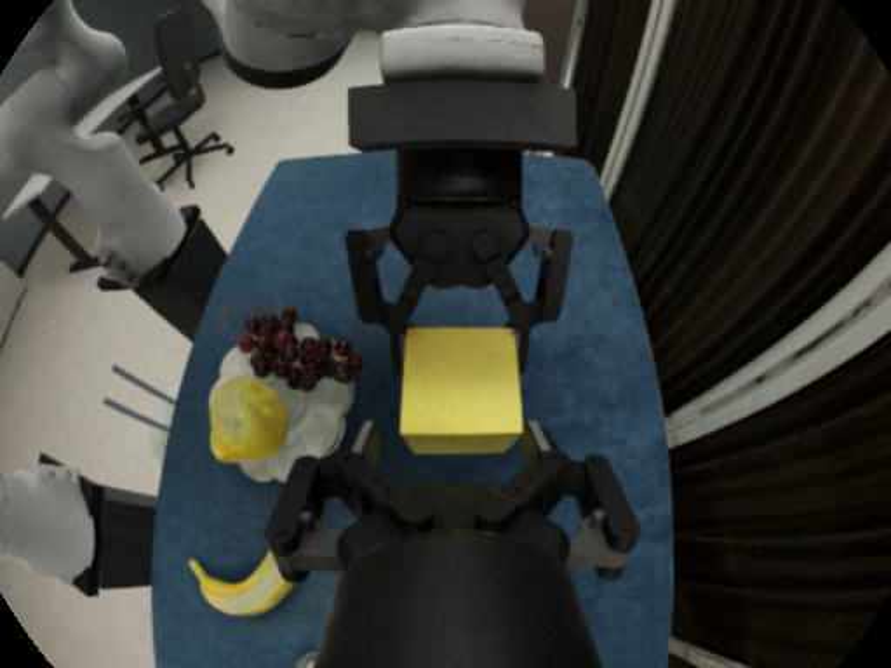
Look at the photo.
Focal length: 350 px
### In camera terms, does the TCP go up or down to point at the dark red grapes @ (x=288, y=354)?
Up.

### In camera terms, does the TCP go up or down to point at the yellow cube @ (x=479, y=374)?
Up.

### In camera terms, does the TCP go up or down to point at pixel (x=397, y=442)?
Down.

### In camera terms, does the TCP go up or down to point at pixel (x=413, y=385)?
Up.

